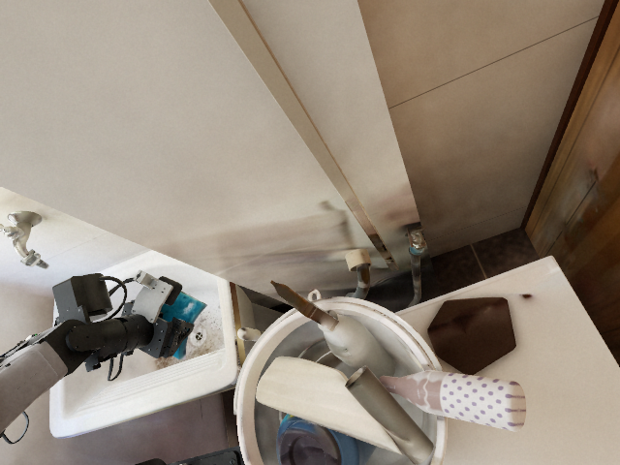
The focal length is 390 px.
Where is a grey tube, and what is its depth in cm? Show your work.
Position in the image: (413, 440)
Opposite edges: (380, 425), (401, 407)
Apparent size = √((401 − 380)² + (425 − 407)²) = 28 px
Physical size ≈ 3.7 cm
Depth = focal length × physical size ÷ apparent size = 390 × 3.7 ÷ 28 = 51.5 cm
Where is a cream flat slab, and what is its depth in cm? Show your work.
Position in the image: (336, 404)
Opposite edges: (327, 427), (346, 377)
Apparent size = √((346 − 327)² + (427 − 377)²) = 53 px
Physical size ≈ 7.1 cm
Depth = focal length × physical size ÷ apparent size = 390 × 7.1 ÷ 53 = 52.2 cm
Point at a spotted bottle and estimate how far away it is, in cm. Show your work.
Position in the image: (437, 390)
Opposite edges: (379, 377), (525, 408)
Apparent size = √((525 − 379)² + (408 − 377)²) = 149 px
Physical size ≈ 18.4 cm
Depth = focal length × physical size ÷ apparent size = 390 × 18.4 ÷ 149 = 48.2 cm
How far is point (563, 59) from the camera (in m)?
0.729
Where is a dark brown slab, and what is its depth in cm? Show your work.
Position in the image: (464, 338)
Opposite edges: (431, 343), (512, 327)
Apparent size = √((512 − 431)² + (343 − 327)²) = 83 px
Physical size ≈ 14.3 cm
Depth = focal length × physical size ÷ apparent size = 390 × 14.3 ÷ 83 = 67.2 cm
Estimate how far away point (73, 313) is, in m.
0.569
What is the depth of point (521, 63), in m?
0.711
